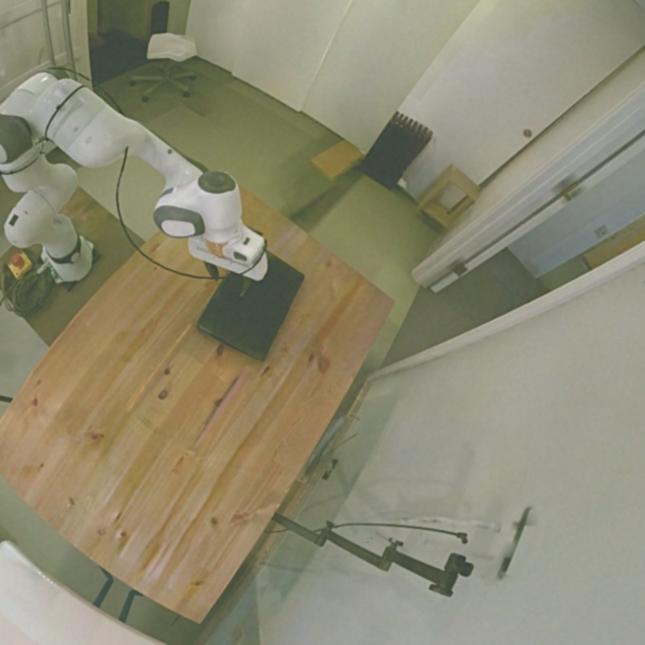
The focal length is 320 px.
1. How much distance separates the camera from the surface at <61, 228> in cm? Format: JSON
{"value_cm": 65.9}
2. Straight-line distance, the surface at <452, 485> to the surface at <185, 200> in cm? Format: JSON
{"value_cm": 84.9}
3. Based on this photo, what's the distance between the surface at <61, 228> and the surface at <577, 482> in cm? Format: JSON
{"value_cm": 130.7}
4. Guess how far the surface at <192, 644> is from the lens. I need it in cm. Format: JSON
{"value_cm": 92.6}
